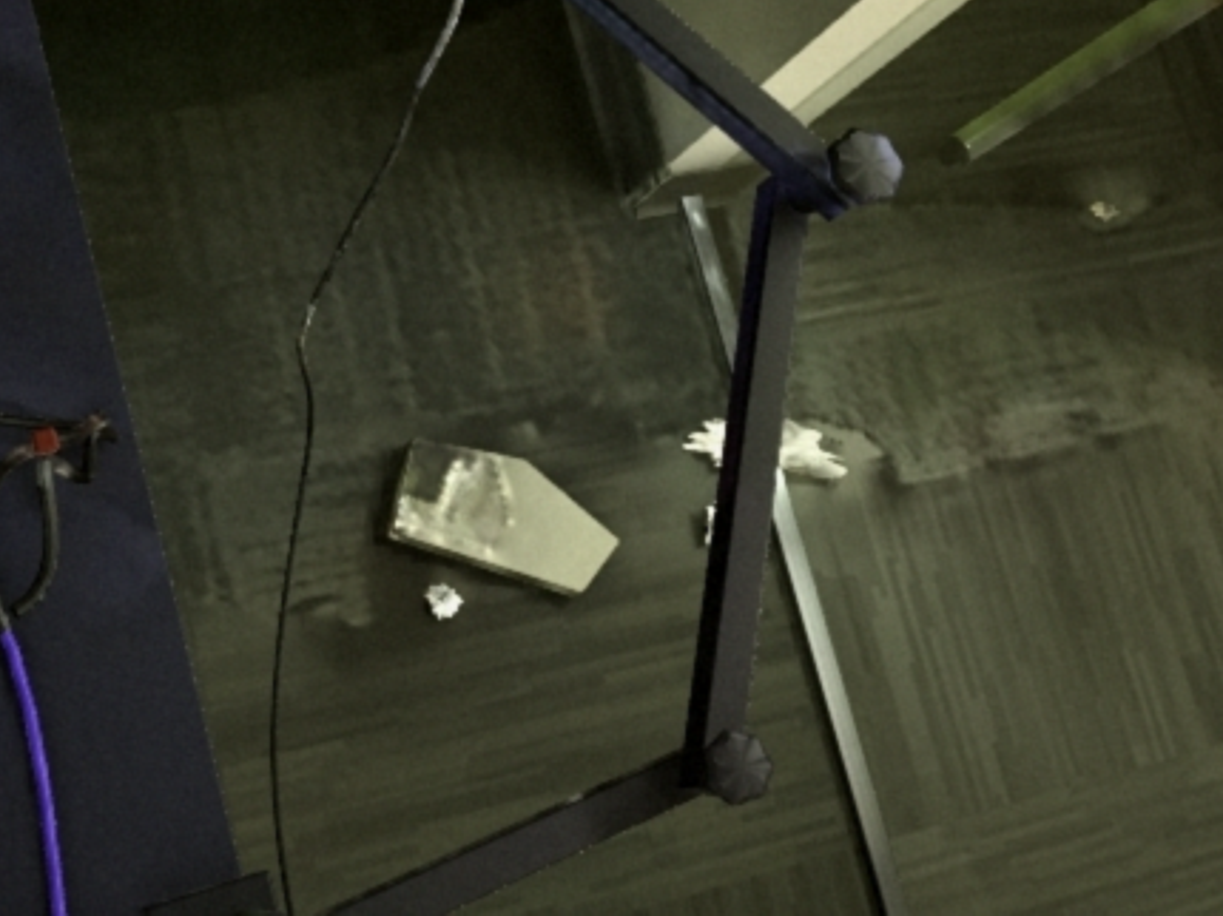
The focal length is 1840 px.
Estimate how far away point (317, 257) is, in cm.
177.6
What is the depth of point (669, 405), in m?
1.822
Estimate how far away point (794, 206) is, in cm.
87.1
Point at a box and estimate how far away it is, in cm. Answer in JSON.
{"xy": [470, 499], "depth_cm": 171.3}
